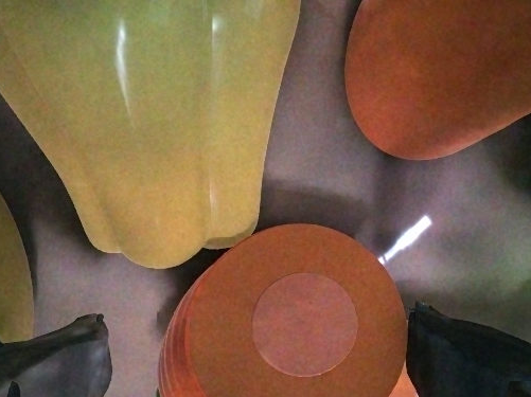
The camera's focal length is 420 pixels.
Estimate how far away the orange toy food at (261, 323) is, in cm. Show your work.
True span ≈ 4.0 cm
Edge pixels: (169, 323), (406, 323)
Span in pixels = 406 - 169 = 237 px
Depth = focal length · true span / span in pixels = 420 · 4.0 / 237 = 7.1 cm
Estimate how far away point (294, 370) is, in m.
0.064
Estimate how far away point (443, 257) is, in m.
0.089
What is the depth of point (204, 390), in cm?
6.0
